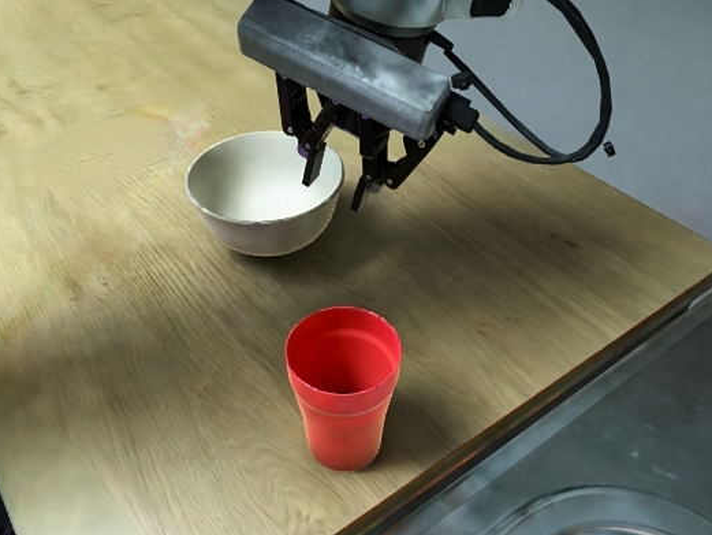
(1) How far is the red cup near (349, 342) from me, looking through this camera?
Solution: Approximately 440 millimetres.
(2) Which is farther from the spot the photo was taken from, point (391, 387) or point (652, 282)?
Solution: Point (652, 282) is deeper.
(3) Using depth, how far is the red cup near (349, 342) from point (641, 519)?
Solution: It comes to 232 millimetres.
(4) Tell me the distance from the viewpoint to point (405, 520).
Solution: That's 428 millimetres.
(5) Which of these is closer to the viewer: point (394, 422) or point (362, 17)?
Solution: point (362, 17)
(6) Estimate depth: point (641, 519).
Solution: I'd say 430 millimetres.
